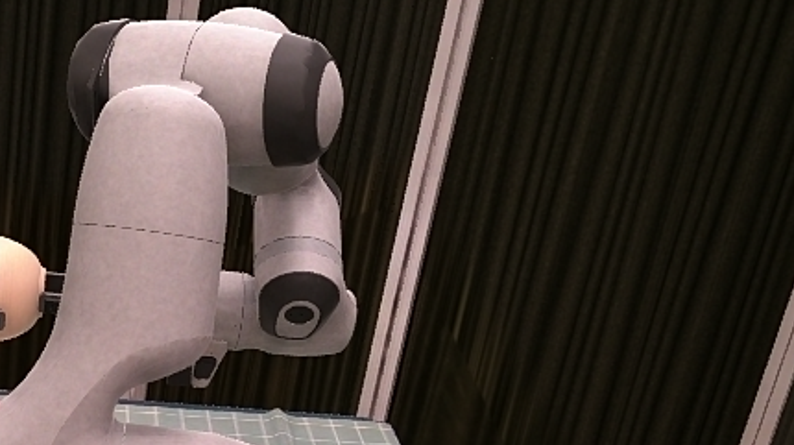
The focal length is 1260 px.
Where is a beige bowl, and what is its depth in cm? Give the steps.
Pixel: (4, 288)
Opposite edges: (8, 339), (17, 241)
Apparent size = √((17 - 8)² + (339 - 241)²) = 98 px
Physical size ≈ 10.5 cm
Distance from the camera = focal length × physical size / apparent size = 1260 × 10.5 / 98 = 135.0 cm
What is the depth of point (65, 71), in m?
2.10
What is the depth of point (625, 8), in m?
1.75
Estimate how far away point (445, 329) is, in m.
1.96
